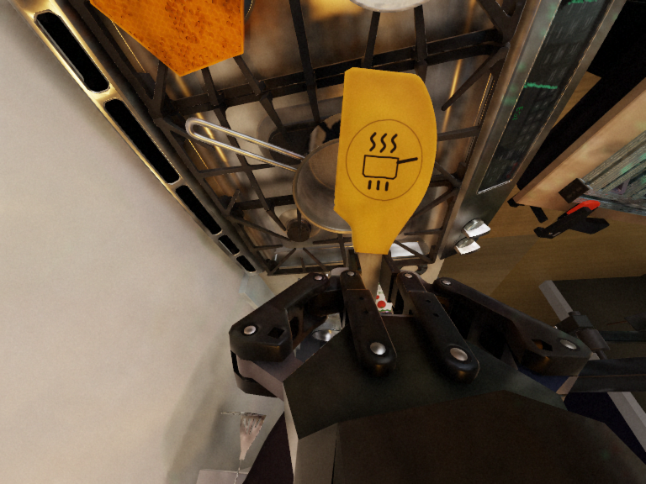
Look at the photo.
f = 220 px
Tell me the distance from the viewpoint to the yellow spatula seen at x=389, y=135. Tell me briefly.
That's 13.7 centimeters.
How much further from the lens than the surface at x=317, y=300 is the steel pot seen at x=313, y=185? Tell me briefly.
Roughly 30.0 centimeters farther from the camera.
Guess how far the range knob seen at x=478, y=227 is from the lens. Tell me briefly.
About 54.0 centimeters.
Would the surface at x=178, y=4 be farther from the viewpoint than the surface at x=235, y=195? Write 1 for yes and 0 for no.
0
Is the surface at x=443, y=296 nearer to the camera than the surface at x=426, y=55, or the other way round? Tell me briefly.
The surface at x=443, y=296, it seems.
I'd like the distance from the camera to the surface at x=338, y=77. Tell me briefly.
32.7 centimeters or so.
What's the length of the vector from the yellow spatula seen at x=389, y=135 to the surface at x=443, y=296? Tell me briefly.
Around 9.9 centimeters.
